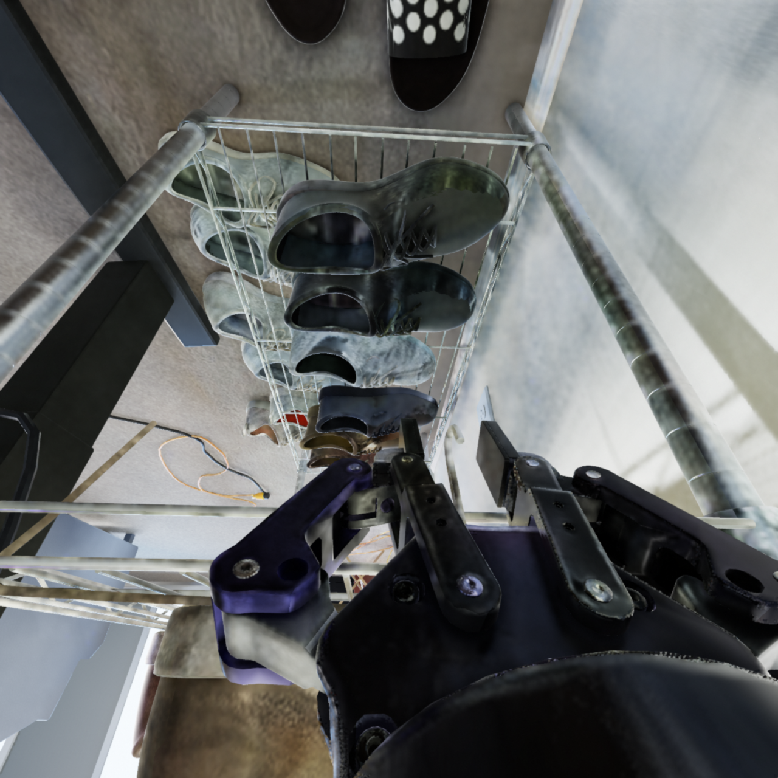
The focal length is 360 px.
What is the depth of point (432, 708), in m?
0.042
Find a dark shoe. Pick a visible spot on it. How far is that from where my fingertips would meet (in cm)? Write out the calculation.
Where the fingertips would meet: at (445, 441), depth ≈ 17.3 cm
Dark shoe: at (338, 242), depth ≈ 45.6 cm
Ahead = object depth - fingertip depth = 45.6 - 17.3 = 28.3 cm
Right of the fingertips ≈ -9.2 cm
Down from the fingertips ≈ -21.1 cm
Total distance = sqrt(ahead^2 + right^2 + down^2) = sqrt(28.3^2 + (-9.2)^2 + (-21.1)^2) = 36.5 cm
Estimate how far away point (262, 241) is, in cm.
57.0
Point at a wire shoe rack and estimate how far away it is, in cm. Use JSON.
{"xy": [720, 474], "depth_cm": 16.6}
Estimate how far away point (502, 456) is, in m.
0.137
